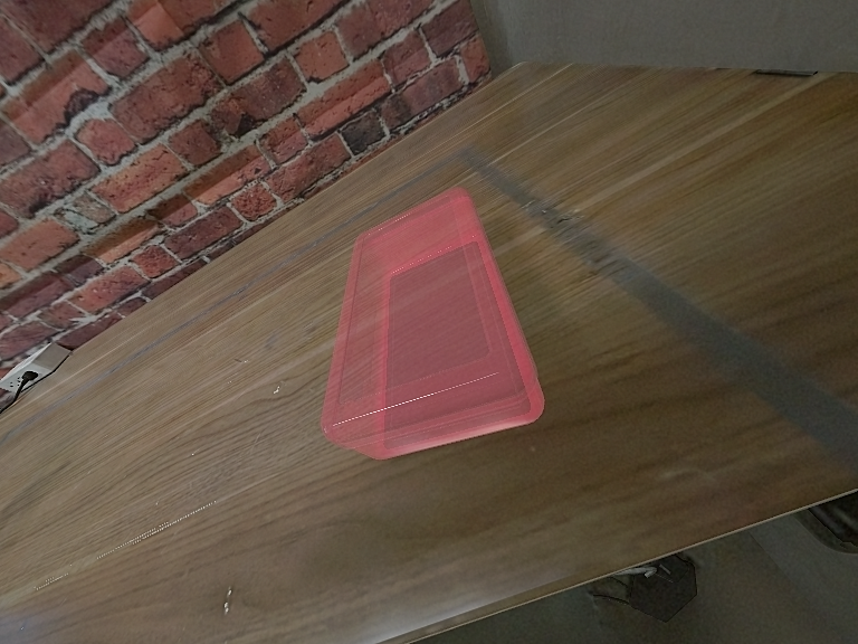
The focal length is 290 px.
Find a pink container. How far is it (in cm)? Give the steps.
Pixel: (429, 343)
Opposite edges: (330, 365), (510, 298)
Apparent span = √((510 − 330)² + (365 − 298)²) = 192 px
Actual span ≈ 11.4 cm
Depth = focal length × actual span ÷ apparent span = 290 × 11.4 ÷ 192 = 17.2 cm
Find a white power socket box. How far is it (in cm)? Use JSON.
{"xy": [27, 379], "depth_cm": 71.9}
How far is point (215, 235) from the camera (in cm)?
69.0
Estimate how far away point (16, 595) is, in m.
0.274
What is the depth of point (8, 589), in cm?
28.4
